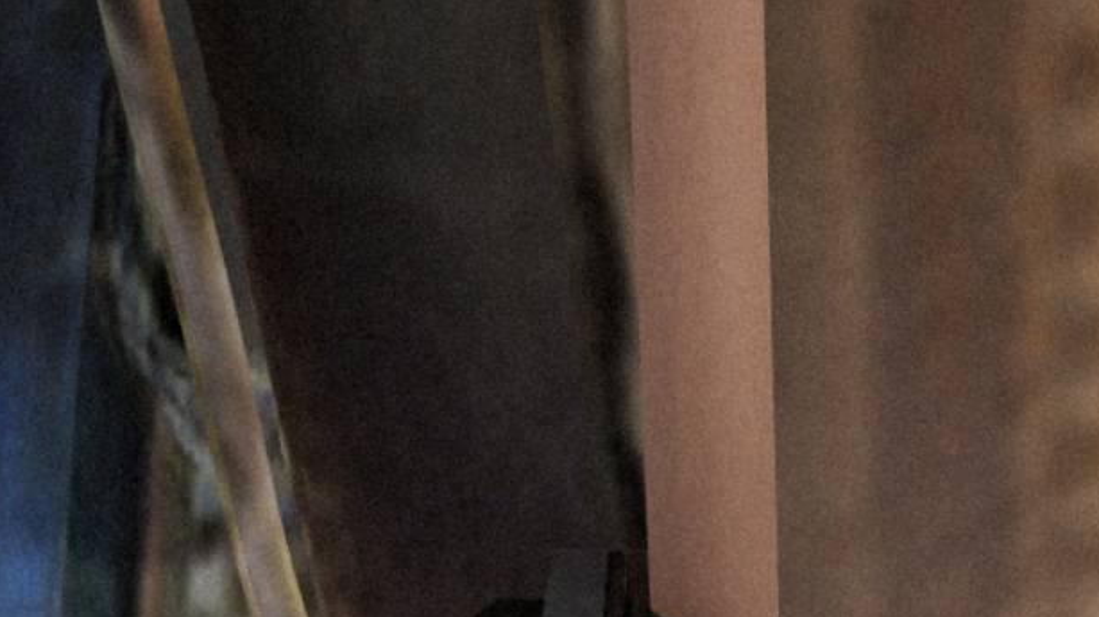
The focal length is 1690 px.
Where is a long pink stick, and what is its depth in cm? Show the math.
Location: (716, 419)
Edge pixels: (637, 266), (769, 263)
Span in pixels = sqrt((769 - 637)^2 + (266 - 263)^2) = 132 px
Physical span ≈ 1.0 cm
Distance from the camera = focal length * physical span / span in pixels = 1690 * 1.0 / 132 = 12.8 cm
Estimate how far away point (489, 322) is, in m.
0.180
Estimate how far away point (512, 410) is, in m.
0.182
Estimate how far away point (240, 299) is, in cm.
29.0
